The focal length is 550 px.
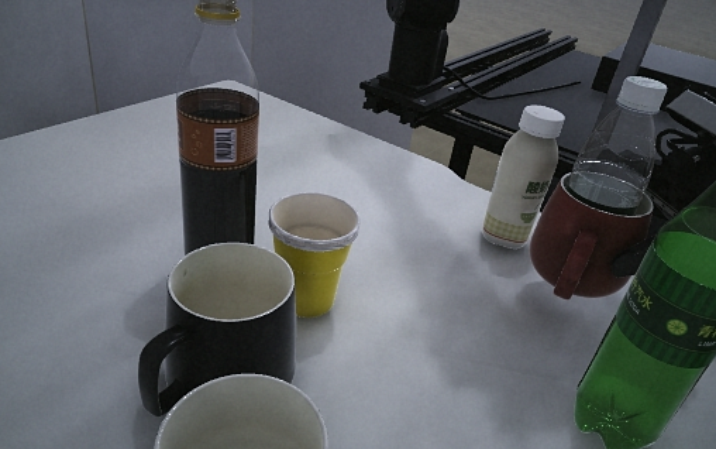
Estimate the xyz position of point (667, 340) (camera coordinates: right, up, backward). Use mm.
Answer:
(186, -70, -332)

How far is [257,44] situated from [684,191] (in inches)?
35.42

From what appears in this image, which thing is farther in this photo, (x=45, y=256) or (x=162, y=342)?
(x=45, y=256)

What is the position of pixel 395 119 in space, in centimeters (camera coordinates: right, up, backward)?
(12.1, 34.0, -178.6)

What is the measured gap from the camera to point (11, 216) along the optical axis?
53.6cm

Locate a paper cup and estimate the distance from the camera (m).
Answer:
(289,218), 0.473 m

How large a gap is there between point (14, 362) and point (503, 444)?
35.4 centimetres

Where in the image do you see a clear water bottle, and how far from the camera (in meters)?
[609,172], 0.439 meters

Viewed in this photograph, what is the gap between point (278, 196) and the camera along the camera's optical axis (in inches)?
24.86

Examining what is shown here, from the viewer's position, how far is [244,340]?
1.113ft

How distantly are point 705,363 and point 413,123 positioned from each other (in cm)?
58.9

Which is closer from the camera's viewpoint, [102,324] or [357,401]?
[357,401]

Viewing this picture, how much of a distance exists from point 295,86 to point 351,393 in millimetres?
1006

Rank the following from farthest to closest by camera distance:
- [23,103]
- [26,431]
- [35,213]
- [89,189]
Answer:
1. [23,103]
2. [89,189]
3. [35,213]
4. [26,431]

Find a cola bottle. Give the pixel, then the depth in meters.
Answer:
(223,184), 0.432 meters

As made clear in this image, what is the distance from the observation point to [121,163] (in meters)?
0.65

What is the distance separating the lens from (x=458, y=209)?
0.66 metres

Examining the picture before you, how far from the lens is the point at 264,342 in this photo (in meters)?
0.35

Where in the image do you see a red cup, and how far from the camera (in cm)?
[594, 240], 44.0 cm

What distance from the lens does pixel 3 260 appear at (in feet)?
1.58

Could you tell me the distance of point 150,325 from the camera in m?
0.44
